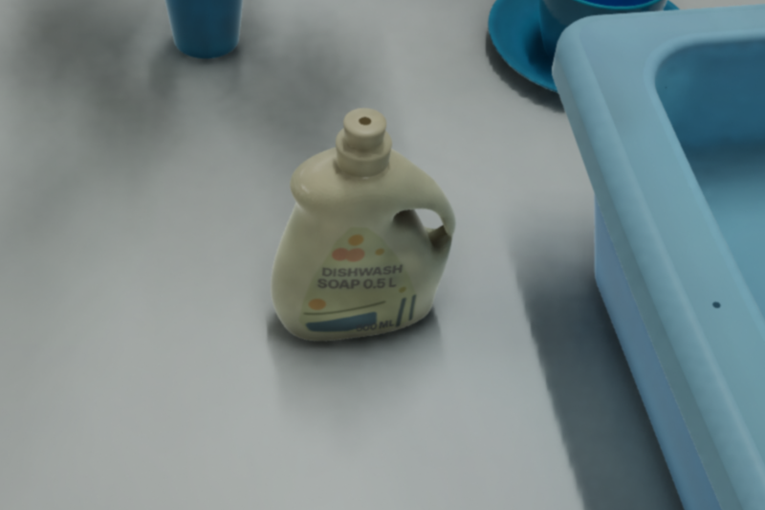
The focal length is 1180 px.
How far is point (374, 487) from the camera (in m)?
0.39
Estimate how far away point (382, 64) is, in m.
0.55
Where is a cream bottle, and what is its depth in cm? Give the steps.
Position in the image: (330, 245)
Opposite edges: (284, 230), (446, 264)
Span in the image = sqrt((446 - 284)^2 + (264 - 230)^2) = 166 px
Physical span: about 6.0 cm
Depth = focal length * physical span / span in the image = 1180 * 6.0 / 166 = 42.7 cm
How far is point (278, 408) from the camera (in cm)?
41.3
